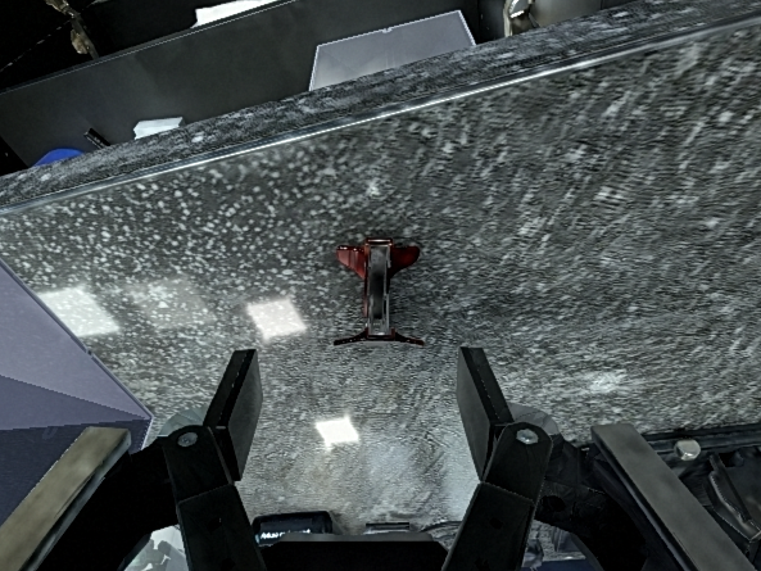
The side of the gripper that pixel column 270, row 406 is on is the left.
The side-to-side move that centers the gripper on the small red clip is 0.6 cm to the right.
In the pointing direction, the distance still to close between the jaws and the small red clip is 5.6 cm.
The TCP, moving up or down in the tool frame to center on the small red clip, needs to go 0.8 cm up.
